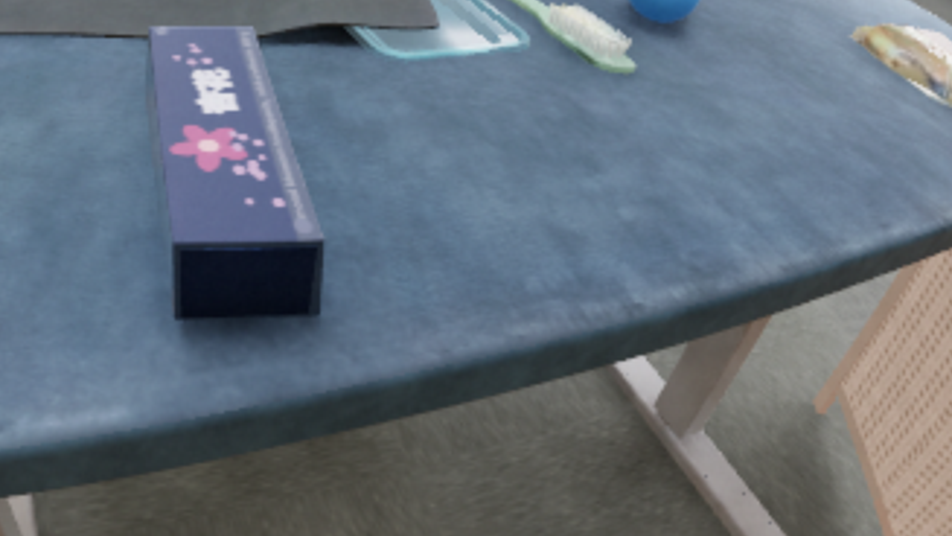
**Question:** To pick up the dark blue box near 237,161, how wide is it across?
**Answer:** Looks like 55 mm.

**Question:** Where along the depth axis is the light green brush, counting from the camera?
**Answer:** The depth is 526 mm.

